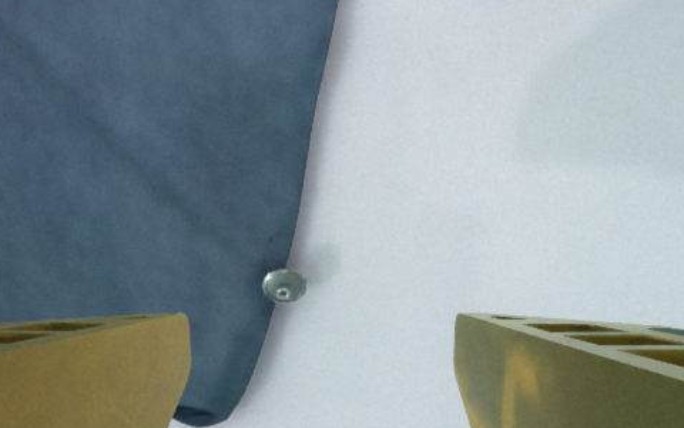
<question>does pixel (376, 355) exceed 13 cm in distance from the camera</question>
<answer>Yes.</answer>
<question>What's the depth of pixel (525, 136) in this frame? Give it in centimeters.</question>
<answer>16</answer>
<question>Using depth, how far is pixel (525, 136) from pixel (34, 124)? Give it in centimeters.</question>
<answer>22</answer>
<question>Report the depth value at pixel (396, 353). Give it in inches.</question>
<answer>7</answer>
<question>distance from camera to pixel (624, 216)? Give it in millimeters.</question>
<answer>159</answer>
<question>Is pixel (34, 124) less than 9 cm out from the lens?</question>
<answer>No.</answer>
